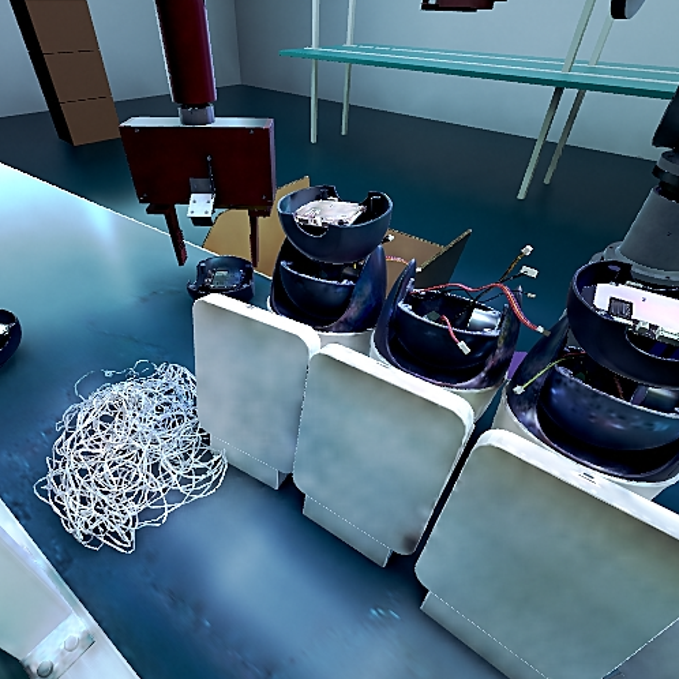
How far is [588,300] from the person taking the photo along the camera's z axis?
0.28 m

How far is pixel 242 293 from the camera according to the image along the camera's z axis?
534 mm

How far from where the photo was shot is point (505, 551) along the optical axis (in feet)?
0.77

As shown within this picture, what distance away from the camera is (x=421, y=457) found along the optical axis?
0.838ft

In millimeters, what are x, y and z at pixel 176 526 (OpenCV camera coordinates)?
(-138, 158, 323)

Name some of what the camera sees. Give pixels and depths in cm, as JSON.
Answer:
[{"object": "white base housing", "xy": [405, 396], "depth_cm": 24.5}]

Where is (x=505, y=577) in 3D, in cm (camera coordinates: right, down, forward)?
(9.5, 14.0, 24.1)

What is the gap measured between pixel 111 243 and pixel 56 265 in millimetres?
102

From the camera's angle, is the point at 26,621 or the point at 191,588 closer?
the point at 26,621

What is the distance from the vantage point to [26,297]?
0.56 m

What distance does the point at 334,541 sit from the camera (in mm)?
326

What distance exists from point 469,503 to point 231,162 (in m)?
0.41

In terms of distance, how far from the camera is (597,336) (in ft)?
0.84

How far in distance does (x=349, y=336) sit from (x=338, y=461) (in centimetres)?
12.3

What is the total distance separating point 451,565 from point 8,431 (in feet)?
1.42

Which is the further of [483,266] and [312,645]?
[483,266]

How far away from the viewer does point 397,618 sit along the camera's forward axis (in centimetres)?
28.8

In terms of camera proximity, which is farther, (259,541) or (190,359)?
(190,359)
